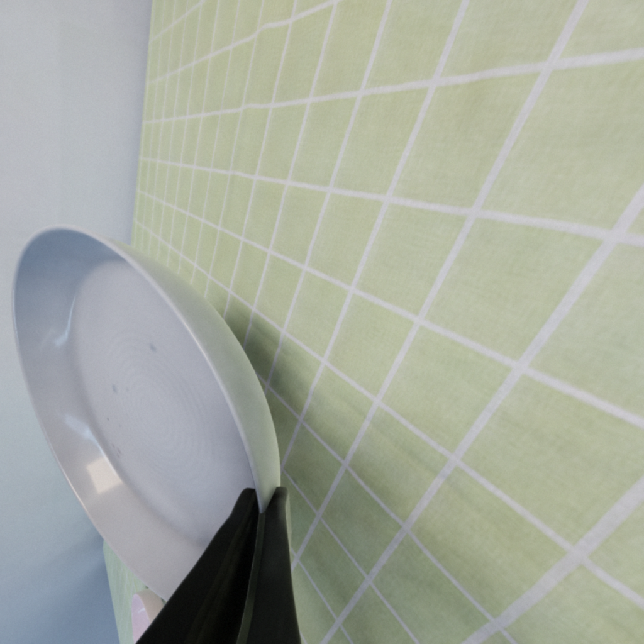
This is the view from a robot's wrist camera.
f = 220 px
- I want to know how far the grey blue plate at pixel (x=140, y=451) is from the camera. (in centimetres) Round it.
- 14 cm
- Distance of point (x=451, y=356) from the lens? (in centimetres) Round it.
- 9 cm
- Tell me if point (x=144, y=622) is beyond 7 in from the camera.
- yes
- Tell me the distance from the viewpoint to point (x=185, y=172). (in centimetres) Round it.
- 25 cm
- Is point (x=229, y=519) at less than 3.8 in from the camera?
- yes
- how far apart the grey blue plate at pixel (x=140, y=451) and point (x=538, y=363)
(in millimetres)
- 207 mm
